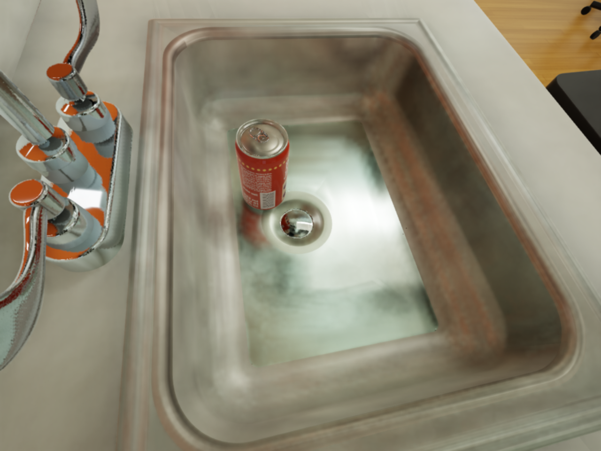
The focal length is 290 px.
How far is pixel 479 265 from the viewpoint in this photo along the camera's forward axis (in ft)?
1.036

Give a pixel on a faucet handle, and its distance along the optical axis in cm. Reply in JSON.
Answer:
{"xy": [13, 330], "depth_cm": 12.3}

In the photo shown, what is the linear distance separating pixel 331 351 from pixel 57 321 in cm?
23.4

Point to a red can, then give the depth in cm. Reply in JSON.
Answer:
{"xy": [268, 155], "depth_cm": 28.7}

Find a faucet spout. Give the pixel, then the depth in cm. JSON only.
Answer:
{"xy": [19, 111], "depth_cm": 16.5}

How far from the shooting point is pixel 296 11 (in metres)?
0.391

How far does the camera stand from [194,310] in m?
0.268

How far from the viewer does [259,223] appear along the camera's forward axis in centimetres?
36.6

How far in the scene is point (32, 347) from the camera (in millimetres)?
185

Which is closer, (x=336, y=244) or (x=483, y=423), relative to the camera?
(x=483, y=423)

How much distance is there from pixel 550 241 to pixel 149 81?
417 mm

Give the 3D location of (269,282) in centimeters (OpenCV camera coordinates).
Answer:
(-3.5, 6.5, 33.1)

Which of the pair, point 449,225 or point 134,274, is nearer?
point 134,274

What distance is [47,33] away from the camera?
323mm

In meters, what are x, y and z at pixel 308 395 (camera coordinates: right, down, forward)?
(0.007, 0.158, 0.268)

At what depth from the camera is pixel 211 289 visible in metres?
0.307

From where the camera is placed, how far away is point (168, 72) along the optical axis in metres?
0.312

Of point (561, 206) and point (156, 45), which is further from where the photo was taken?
point (156, 45)

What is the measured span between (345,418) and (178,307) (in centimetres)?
14.4

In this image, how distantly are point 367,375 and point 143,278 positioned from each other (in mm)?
224
